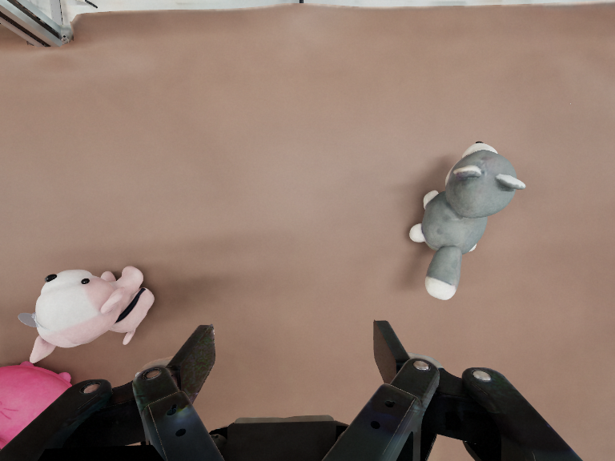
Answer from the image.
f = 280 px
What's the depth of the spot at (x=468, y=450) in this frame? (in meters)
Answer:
Roughly 0.095 m.
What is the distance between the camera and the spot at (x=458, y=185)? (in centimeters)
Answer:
Maybe 44.7 cm.
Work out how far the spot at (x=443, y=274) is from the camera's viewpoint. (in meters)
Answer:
That's 0.487 m.
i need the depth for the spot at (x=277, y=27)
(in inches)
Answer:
I'd say 20.6 in.
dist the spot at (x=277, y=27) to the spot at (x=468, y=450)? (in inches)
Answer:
Around 25.1 in.
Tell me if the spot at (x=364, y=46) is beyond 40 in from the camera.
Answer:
no
